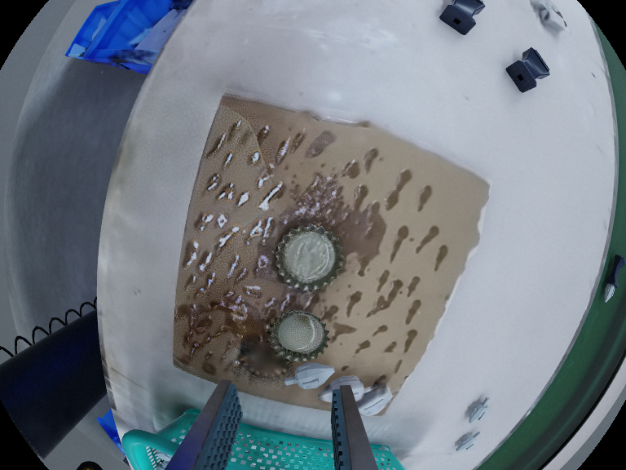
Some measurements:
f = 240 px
Query: Please estimate the fingertips' distance from the bottle cap near (317, 254).
Result: Around 7.2 cm to the bottle cap near (317, 254).
Query: What left/right and up/down correction puts the point at (293, 131) dead ahead of the jaws?
Result: Shift 0.3 cm right and 12.1 cm up.
Query: the point at (232, 277) or the point at (424, 290) closer to fingers
Result: It's the point at (232, 277) that's closer.
